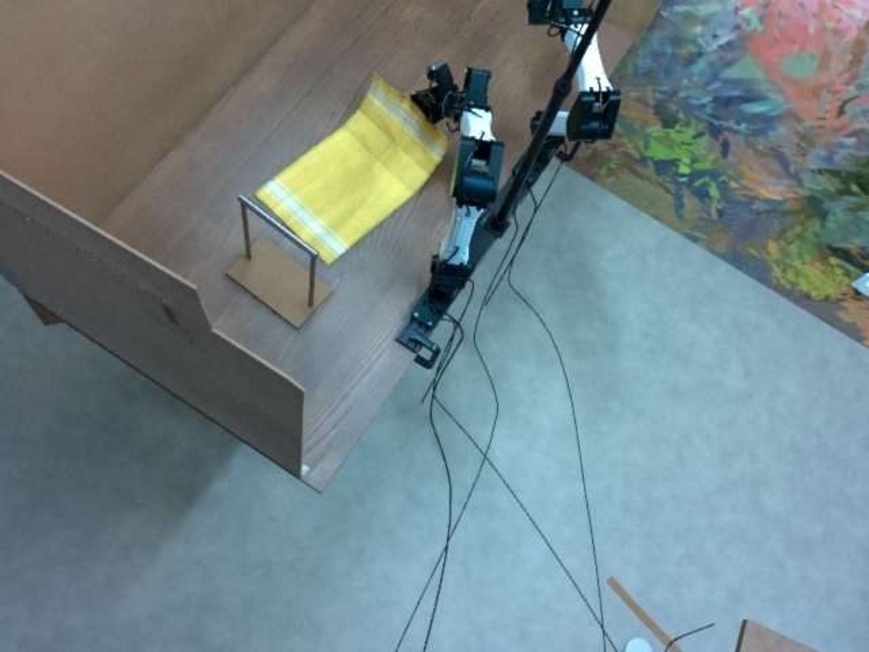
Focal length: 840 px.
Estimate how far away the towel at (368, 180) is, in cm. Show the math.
Real size ≈ 26.7 cm
Edges: (325, 138), (396, 208)
Size in pixels = √((396 - 325)² + (208 - 138)²) = 100 px
Distance = focal length × real size / size in pixels = 840 × 26.7 / 100 = 224.3 cm
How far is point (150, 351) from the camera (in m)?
1.62
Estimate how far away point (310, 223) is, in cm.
207.5
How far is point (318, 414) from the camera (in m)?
1.91
